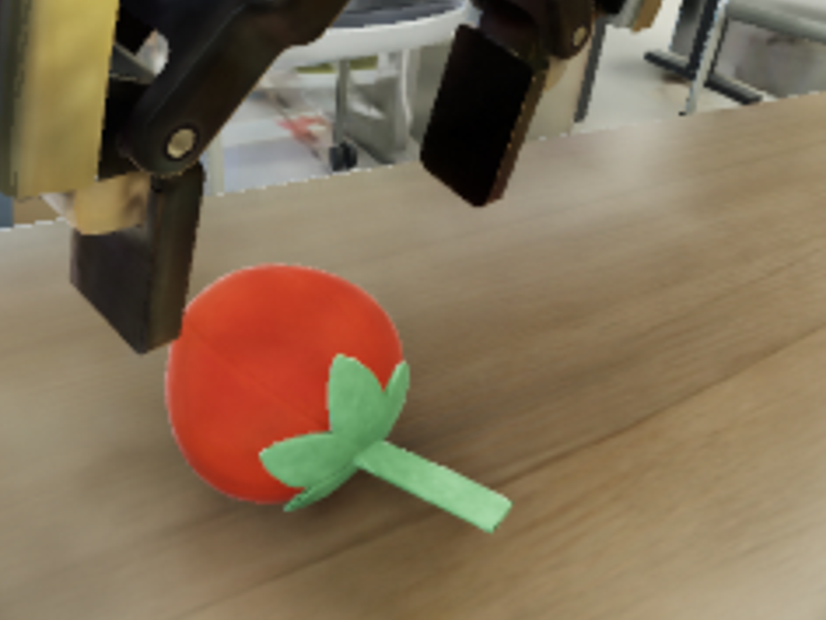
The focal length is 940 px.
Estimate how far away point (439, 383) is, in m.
0.260
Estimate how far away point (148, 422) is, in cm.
23.1
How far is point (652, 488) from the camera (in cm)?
23.5
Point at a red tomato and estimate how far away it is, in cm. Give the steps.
Pixel: (295, 411)
Opposite edges: (334, 490), (355, 284)
Size in pixels = sqrt((355 - 334)**2 + (490 - 284)**2) = 207 px
Real size ~ 4.4 cm
Depth = focal length * real size / size in pixels = 940 * 4.4 / 207 = 20.0 cm
